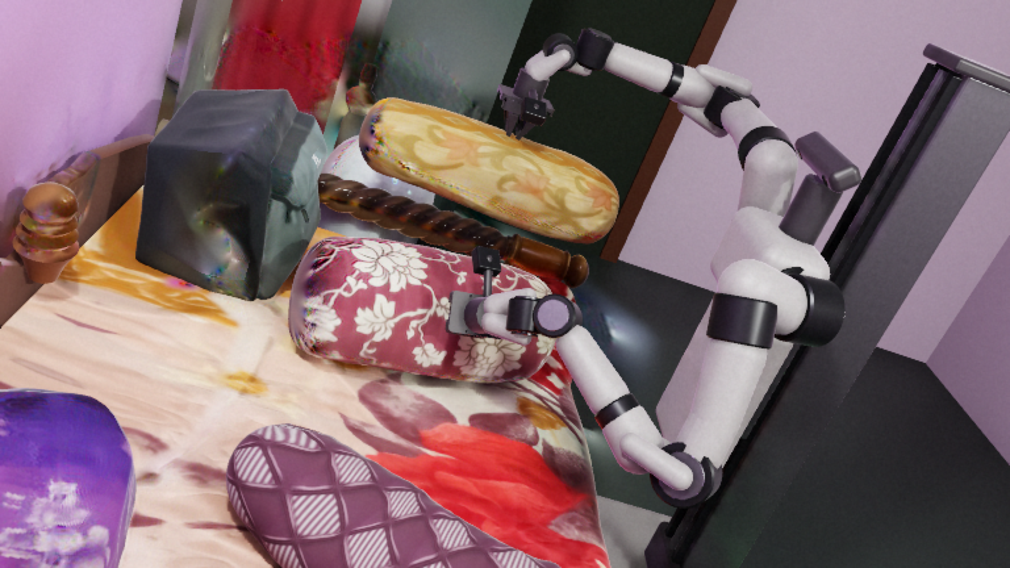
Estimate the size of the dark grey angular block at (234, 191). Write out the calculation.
True size ≈ 30.0 cm
Endpoints: (144, 181), (319, 201)
Size in pixels = √((319 - 144)² + (201 - 181)²) = 176 px
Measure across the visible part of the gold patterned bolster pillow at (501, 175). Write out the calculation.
True size ≈ 50.4 cm
Endpoints: (361, 125), (616, 216)
Size in pixels = √((616 - 361)² + (216 - 125)²) = 271 px
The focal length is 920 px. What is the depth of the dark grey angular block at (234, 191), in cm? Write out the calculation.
Depth = focal length · true size / size in pixels = 920 · 30.0 / 176 = 156.8 cm
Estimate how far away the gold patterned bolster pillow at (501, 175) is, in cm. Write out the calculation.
Depth = focal length · true size / size in pixels = 920 · 50.4 / 271 = 171.1 cm
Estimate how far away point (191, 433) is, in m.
1.234
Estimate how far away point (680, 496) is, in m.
1.226
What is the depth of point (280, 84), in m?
2.345
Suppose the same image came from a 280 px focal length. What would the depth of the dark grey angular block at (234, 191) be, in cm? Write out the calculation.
Depth = focal length · true size / size in pixels = 280 · 30.0 / 176 = 47.7 cm
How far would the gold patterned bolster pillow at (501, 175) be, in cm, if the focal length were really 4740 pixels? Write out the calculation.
Depth = focal length · true size / size in pixels = 4740 · 50.4 / 271 = 881.5 cm
